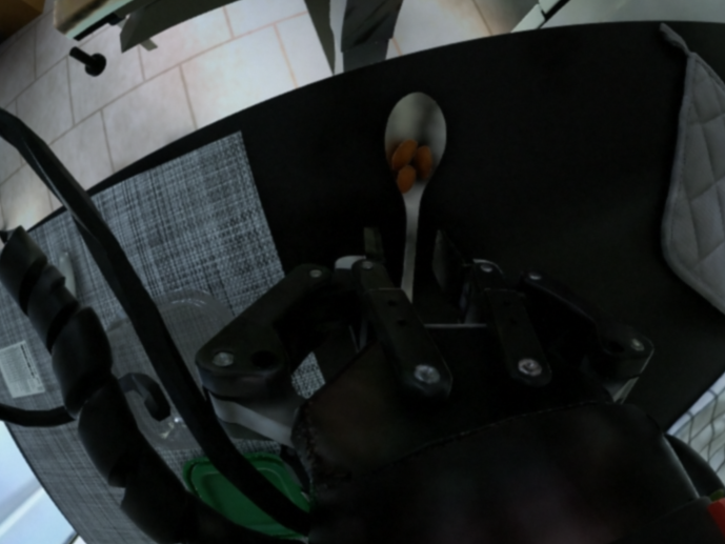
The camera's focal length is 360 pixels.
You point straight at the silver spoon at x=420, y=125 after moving 1.3 centimetres to the right and 5.4 centimetres up.
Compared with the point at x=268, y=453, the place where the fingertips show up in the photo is higher.
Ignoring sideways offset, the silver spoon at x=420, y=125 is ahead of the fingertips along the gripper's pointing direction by 4.2 centimetres.
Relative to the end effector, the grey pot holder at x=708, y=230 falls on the right.
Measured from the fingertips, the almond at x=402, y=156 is 4.9 centimetres away.
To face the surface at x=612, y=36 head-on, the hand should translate 17.7 centimetres to the right and 13.8 centimetres up.
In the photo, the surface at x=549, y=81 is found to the right of the gripper.
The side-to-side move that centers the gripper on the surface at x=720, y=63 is 35.7 centimetres to the right.
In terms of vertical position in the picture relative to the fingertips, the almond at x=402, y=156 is further up.
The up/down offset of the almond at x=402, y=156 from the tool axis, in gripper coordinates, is 3.8 centimetres up.
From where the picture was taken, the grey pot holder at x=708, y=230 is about 19.7 centimetres away.
